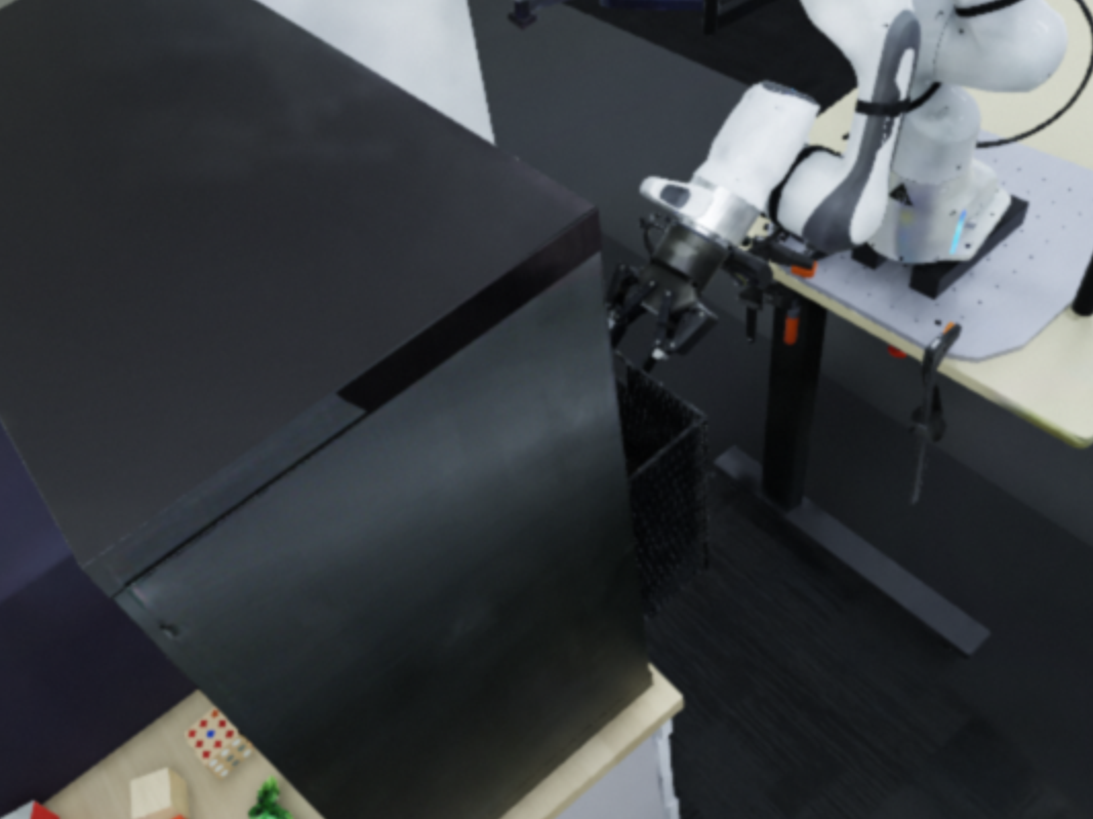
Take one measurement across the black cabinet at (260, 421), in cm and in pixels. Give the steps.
Real size ≈ 38.7 cm
Endpoints: (60, 531), (600, 237)
Size in pixels = √((600 − 60)² + (531 − 237)²) = 615 px
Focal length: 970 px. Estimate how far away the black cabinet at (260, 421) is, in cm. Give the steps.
Depth = focal length × real size ÷ size in pixels = 970 × 38.7 ÷ 615 = 61.0 cm
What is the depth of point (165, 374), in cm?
63.2
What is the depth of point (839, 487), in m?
2.278
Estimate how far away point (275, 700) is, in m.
0.732
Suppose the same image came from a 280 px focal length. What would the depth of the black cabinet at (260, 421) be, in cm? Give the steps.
Depth = focal length × real size ÷ size in pixels = 280 × 38.7 ÷ 615 = 17.6 cm
